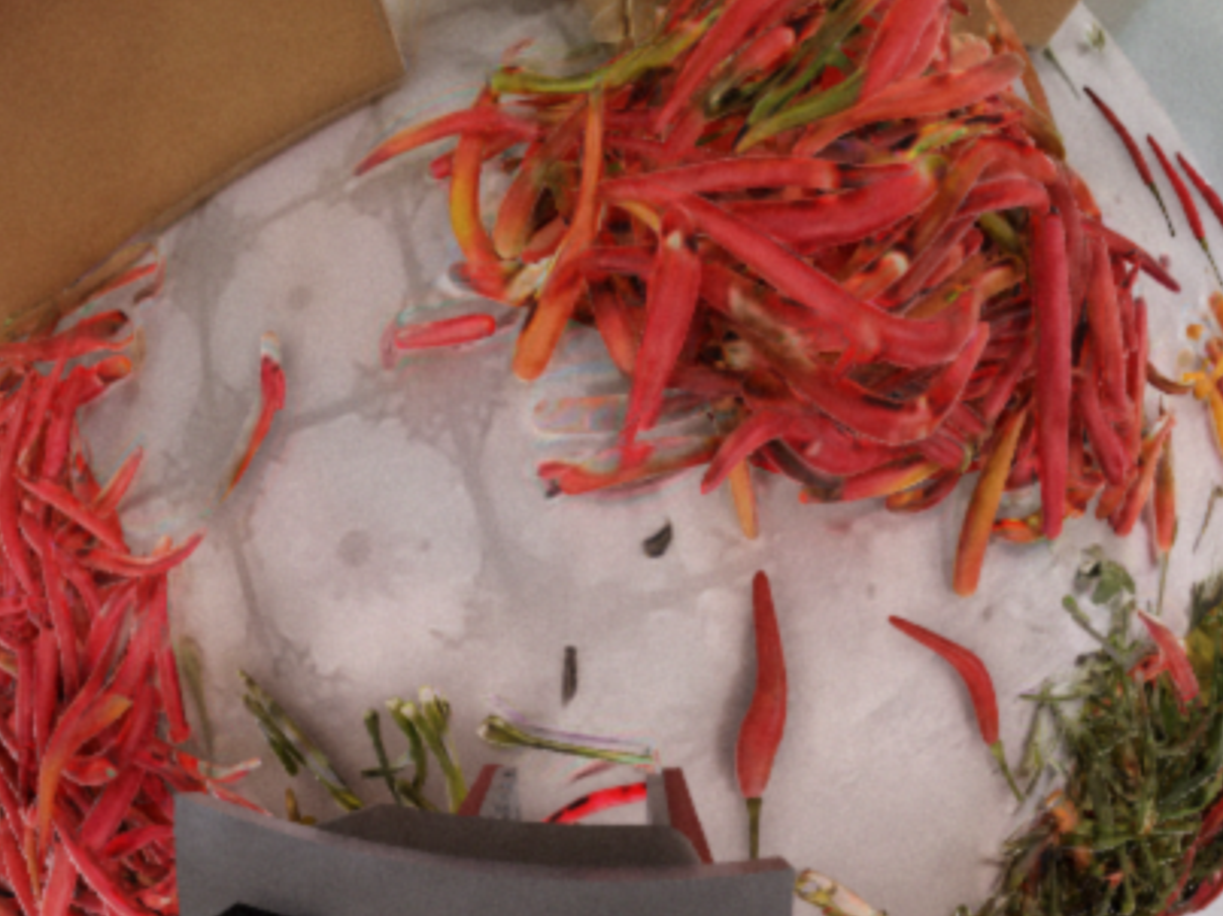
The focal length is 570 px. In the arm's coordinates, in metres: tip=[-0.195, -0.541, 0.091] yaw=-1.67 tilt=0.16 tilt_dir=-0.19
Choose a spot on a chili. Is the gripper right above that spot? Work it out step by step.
Chili: pixel (53, 583)
Where the gripper would land: (589, 736)
Gap right in the picture ≈ -0.190 m
Gap up in the picture ≈ 0.024 m
Picture right, in the arm's axes = (cos(yaw), sin(yaw)) = (cos(-1.67), sin(-1.67)) = (-0.099, -0.995)
Picture up, in the arm's axes = (-sin(yaw), cos(yaw)) = (0.995, -0.099)
Move = gap right · picture right + gap up · picture up = -0.190 · (-0.099, -0.995) + 0.024 · (0.995, -0.099) = (0.043, 0.187) m
Target = tip + move = (-0.195, -0.541) + (0.043, 0.187) = (-0.152, -0.354) m
Length of the move = √(0.043² + 0.187²) = 0.192 m
Lined up (within 0.02 m)? 0.192 ≥ 0.02, so no
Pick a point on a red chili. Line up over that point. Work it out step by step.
Red chili: pixel (757, 768)
Where the gripper would land: (589, 736)
Gap right in the picture ≈ 0.044 m
Gap up in the picture ≈ -0.008 m
Picture right, in the arm's axes = (cos(yaw), sin(yaw)) = (cos(-1.67), sin(-1.67)) = (-0.099, -0.995)
Picture up, in the arm's axes = (-sin(yaw), cos(yaw)) = (0.995, -0.099)
Move = gap right · picture right + gap up · picture up = 0.044 · (-0.099, -0.995) + (-0.008) · (0.995, -0.099) = (-0.012, -0.043) m
Target = tip + move = (-0.195, -0.541) + (-0.012, -0.043) = (-0.207, -0.584) m
Length of the move = √((-0.012)² + (-0.043)²) = 0.045 m
Lined up already (within 0.02 m)? 0.045 ≥ 0.02, so no
